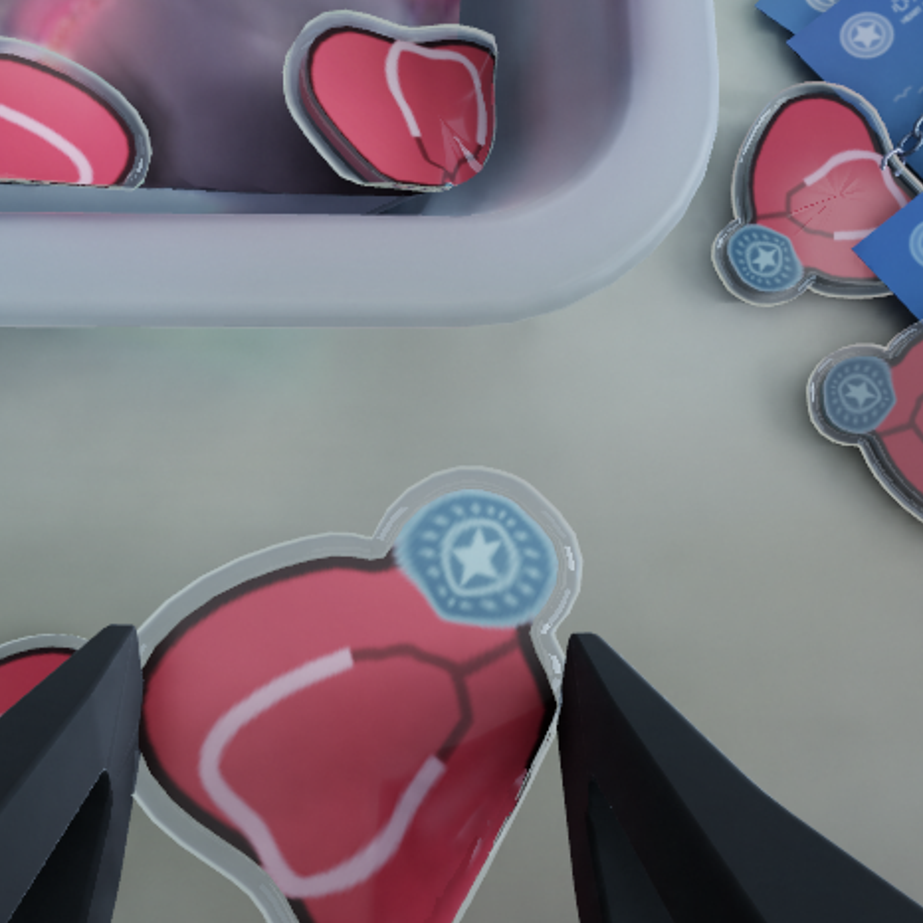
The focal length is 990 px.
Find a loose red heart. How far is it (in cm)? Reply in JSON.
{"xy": [367, 660], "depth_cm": 11.1}
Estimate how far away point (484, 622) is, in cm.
11.2
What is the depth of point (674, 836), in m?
0.073
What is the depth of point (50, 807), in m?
0.079
